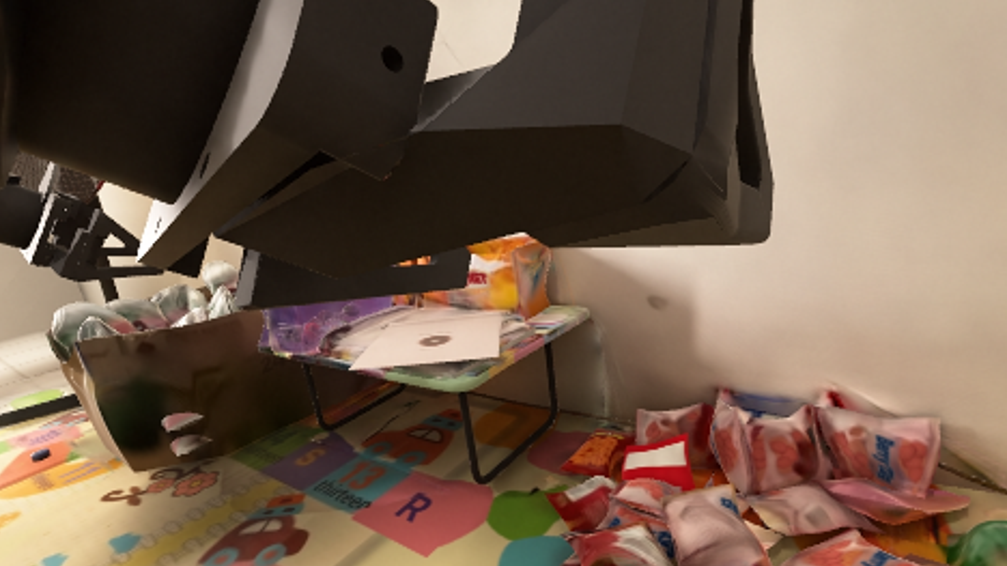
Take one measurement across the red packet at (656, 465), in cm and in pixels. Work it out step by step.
Actual size ~ 7.8 cm
Opposite edges: (621, 470), (688, 462)
Size in the image = sqrt((688 - 621)**2 + (470 - 462)**2) = 67 px
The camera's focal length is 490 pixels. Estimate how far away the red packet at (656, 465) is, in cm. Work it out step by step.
Distance from the camera = focal length * actual size / size in the image = 490 * 7.8 / 67 = 57.0 cm
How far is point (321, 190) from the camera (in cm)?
6.0
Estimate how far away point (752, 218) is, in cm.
9.0
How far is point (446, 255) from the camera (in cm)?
17.9
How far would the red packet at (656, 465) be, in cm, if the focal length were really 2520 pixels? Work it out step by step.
Distance from the camera = focal length * actual size / size in the image = 2520 * 7.8 / 67 = 293.4 cm
